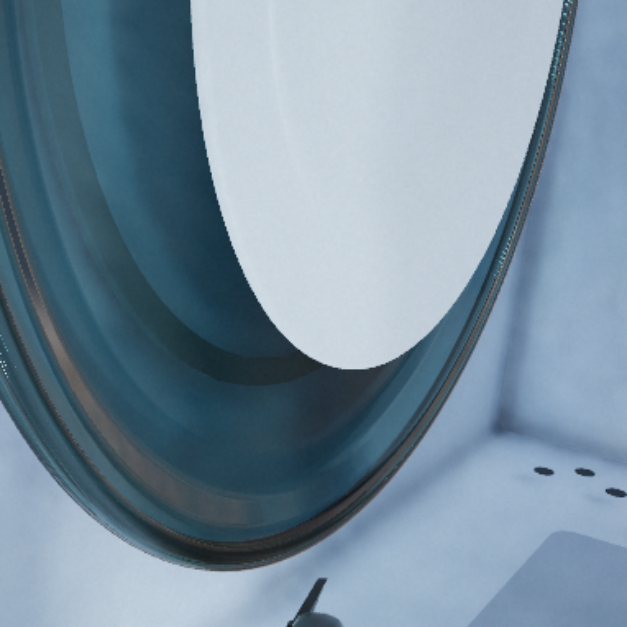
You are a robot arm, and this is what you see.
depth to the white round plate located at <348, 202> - 21 cm.
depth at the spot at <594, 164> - 34 cm.
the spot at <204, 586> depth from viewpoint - 22 cm.
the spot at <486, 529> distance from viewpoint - 29 cm.
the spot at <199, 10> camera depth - 14 cm.
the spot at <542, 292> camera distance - 36 cm.
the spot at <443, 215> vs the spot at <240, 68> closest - The spot at <240, 68>.
